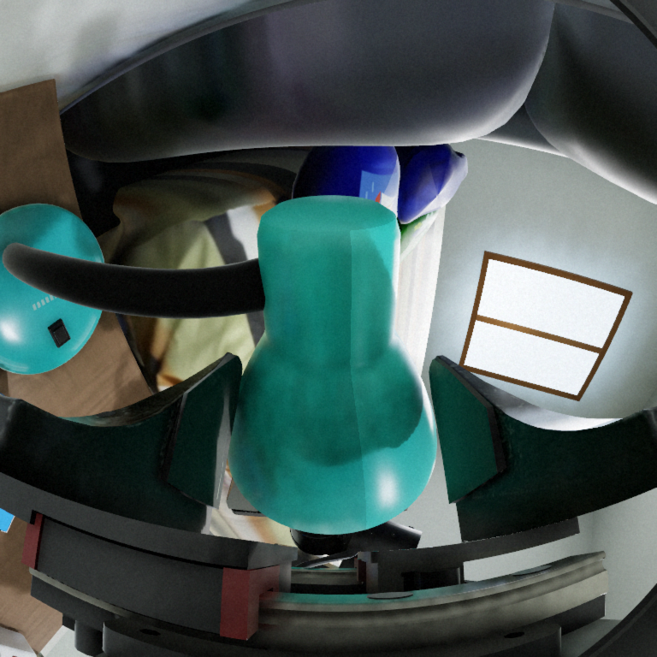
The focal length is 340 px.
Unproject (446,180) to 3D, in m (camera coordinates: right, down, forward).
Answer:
(0.218, -0.273, 0.555)

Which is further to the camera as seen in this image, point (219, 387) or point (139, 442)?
point (219, 387)

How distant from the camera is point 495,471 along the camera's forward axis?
0.08m

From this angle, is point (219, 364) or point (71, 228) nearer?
point (219, 364)

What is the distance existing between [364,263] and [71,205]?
0.856 feet

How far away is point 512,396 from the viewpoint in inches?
3.62

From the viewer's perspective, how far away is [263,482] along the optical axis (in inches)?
5.10

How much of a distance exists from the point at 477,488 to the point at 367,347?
6.2cm

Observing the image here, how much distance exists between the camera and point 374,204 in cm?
11.2

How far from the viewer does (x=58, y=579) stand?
23 mm

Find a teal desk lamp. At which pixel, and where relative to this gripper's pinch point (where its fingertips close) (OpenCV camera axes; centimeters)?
(48, 327), offset (-21.4, -1.2, 5.1)

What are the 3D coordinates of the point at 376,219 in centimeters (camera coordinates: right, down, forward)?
(1.5, -3.4, 10.0)

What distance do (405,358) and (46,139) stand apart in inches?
11.71

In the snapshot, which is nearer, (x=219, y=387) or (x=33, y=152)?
(x=219, y=387)

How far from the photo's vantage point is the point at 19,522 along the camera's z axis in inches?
7.41

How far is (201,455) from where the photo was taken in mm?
103

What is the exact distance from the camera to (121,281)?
0.374 feet

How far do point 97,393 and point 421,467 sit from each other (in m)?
0.30
